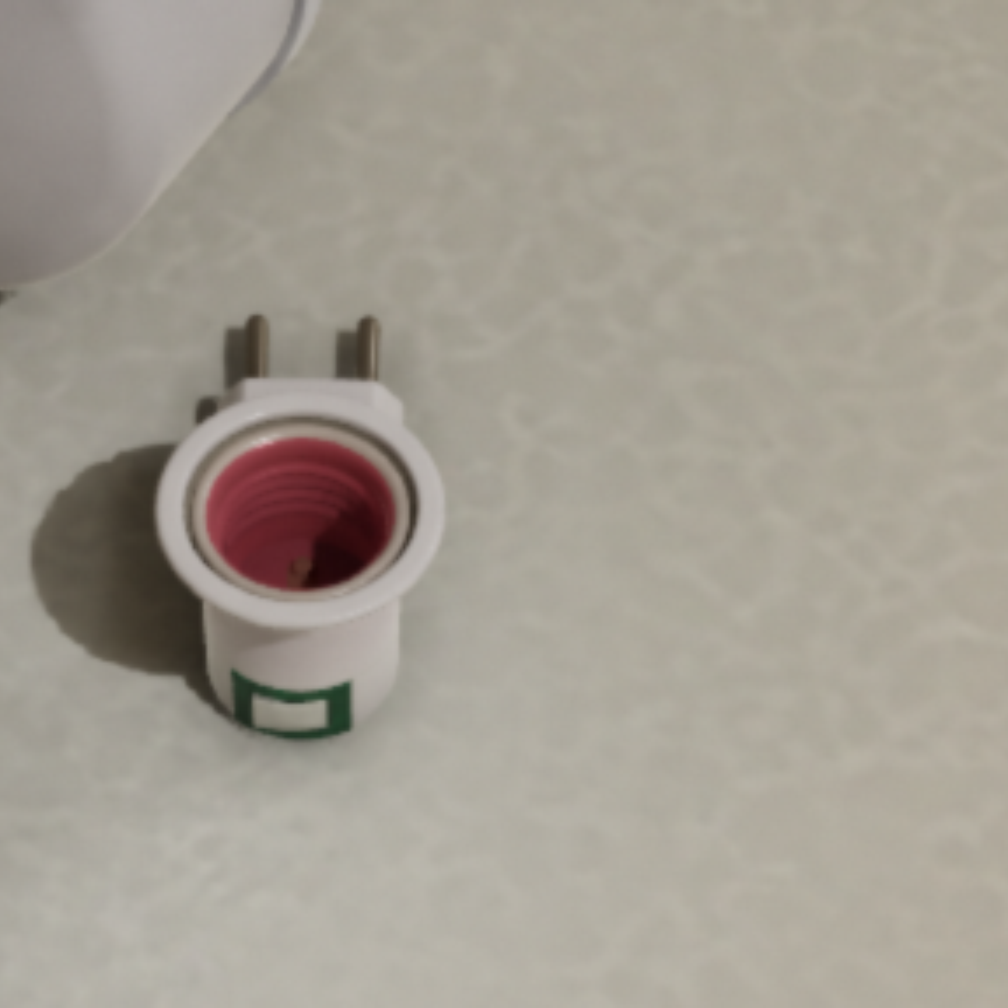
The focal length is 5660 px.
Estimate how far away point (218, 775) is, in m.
0.944
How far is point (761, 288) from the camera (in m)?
1.002
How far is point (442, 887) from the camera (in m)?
0.931
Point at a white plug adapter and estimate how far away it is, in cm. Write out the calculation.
Pixel: (288, 621)
Edge pixels: (175, 570), (436, 471)
Size in pixels = sqrt((436 - 175)^2 + (570 - 471)^2) = 279 px
Physical size ≈ 4.6 cm
Depth = focal length * physical size / size in pixels = 5660 * 4.6 / 279 = 93.3 cm
